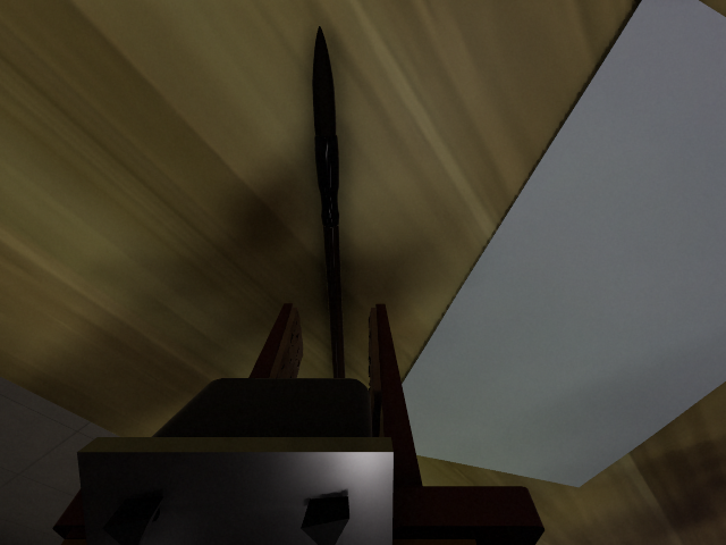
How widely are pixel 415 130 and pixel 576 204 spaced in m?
0.085

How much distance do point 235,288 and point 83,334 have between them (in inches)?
4.05

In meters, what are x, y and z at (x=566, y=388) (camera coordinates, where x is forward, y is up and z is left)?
(0.211, -0.080, -0.140)

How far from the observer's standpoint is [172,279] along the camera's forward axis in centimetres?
16.6

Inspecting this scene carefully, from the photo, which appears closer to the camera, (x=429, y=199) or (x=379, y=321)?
(x=379, y=321)

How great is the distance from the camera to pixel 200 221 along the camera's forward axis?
15.0 centimetres

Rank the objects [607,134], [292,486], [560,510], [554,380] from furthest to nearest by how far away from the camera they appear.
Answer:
[560,510] > [554,380] > [607,134] > [292,486]

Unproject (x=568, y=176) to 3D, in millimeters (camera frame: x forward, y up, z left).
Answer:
(139, 43, -93)

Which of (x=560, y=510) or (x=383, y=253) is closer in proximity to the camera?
(x=383, y=253)

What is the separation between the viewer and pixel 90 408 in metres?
0.219

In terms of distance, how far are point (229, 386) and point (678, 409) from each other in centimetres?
31.8

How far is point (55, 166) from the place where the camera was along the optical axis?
13.6cm

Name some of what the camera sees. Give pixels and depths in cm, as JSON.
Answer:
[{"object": "sumi brush", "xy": [320, 94], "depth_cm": 11.5}]

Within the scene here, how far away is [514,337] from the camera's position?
0.186 m

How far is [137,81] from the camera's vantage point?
12.1 cm

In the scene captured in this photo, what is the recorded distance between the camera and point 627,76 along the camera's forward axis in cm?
11.9

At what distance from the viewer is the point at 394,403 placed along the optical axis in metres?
0.079

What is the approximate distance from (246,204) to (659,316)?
23.8 centimetres
